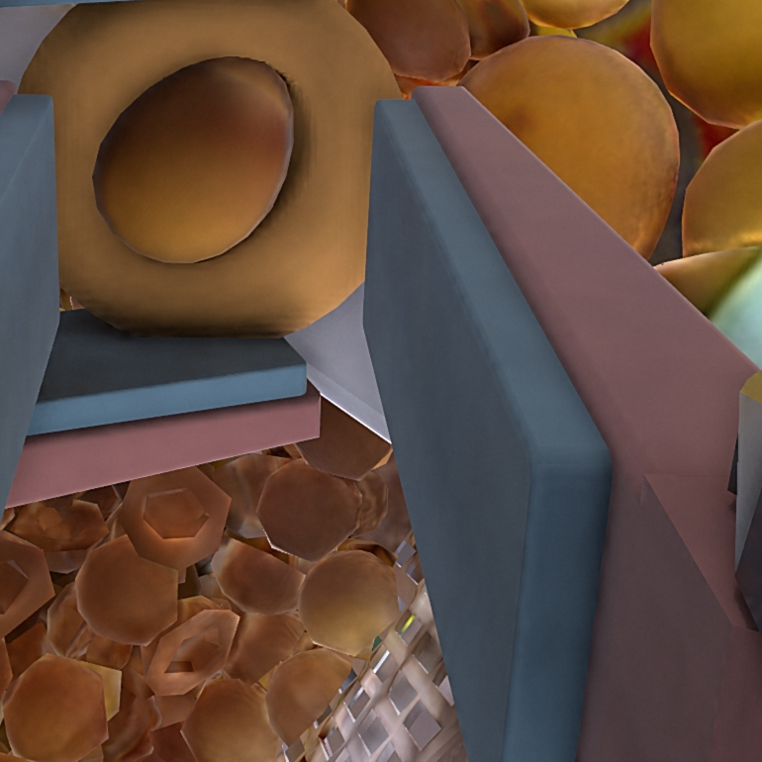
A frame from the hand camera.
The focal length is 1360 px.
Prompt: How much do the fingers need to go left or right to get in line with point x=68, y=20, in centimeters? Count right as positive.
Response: -1.2

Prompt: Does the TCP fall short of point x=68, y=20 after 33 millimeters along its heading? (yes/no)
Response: no

